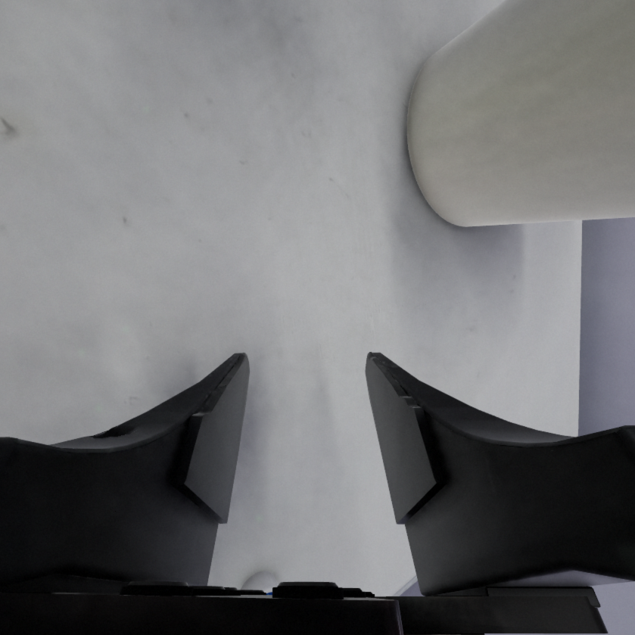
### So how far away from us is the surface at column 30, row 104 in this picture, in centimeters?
That's 14.6 centimeters.

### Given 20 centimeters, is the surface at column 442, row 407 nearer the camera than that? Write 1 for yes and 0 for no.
1

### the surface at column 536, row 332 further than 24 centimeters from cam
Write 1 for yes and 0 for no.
1

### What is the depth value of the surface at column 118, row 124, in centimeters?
I'd say 16.6 centimeters.

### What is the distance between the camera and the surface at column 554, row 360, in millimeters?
Close to 473 millimeters.

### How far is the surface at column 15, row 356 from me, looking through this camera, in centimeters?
15.5 centimeters, roughly.

